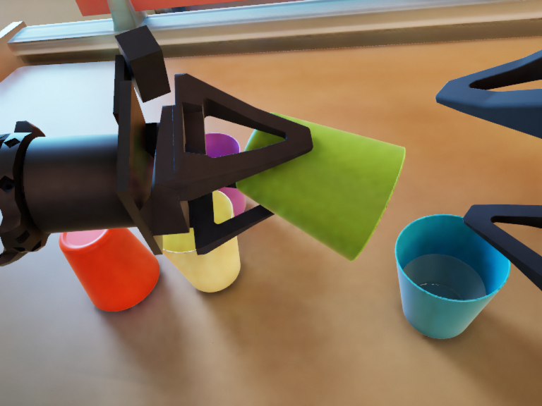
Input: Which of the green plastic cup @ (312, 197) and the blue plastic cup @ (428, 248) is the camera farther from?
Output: blue plastic cup
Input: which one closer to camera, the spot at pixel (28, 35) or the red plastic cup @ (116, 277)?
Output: red plastic cup @ (116, 277)
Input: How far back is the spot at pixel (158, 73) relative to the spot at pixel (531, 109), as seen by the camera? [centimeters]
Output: 12.8
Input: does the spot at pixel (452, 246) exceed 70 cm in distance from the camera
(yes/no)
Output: No
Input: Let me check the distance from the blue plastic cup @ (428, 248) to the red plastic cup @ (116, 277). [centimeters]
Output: 28.7
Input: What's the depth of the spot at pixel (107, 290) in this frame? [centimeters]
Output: 38.6
